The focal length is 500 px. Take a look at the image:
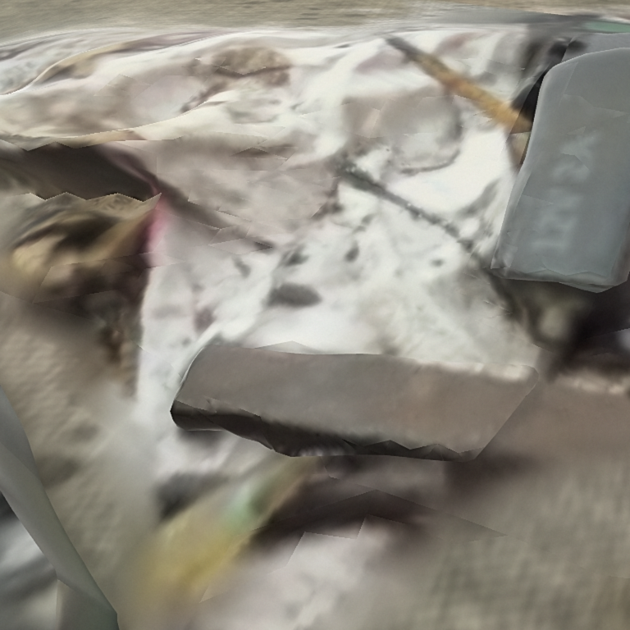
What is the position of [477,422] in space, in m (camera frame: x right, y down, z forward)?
(0.050, 0.033, 0.155)

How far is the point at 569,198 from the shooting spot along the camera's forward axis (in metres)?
0.175

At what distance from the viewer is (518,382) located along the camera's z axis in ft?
0.566

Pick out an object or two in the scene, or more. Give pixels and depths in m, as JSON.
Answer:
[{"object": "grey-brown slab", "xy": [354, 420], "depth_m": 0.155}]

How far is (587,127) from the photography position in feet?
0.573

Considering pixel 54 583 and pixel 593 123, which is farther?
pixel 593 123

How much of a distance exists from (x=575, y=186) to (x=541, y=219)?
0.015m

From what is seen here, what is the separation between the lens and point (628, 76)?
17.1 centimetres

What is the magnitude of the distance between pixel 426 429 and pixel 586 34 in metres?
0.277

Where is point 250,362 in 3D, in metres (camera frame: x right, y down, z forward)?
(-0.021, 0.016, 0.168)

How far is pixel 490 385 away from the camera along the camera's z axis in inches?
6.64

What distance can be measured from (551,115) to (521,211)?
0.041 m

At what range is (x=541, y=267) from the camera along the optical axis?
176mm

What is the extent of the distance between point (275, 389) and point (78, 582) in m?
0.073

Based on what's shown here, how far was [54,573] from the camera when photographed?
0.339 ft

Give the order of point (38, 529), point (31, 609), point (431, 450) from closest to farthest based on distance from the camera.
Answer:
point (31, 609) → point (38, 529) → point (431, 450)

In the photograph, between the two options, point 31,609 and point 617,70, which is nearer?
point 31,609

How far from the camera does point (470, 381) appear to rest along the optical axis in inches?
6.63
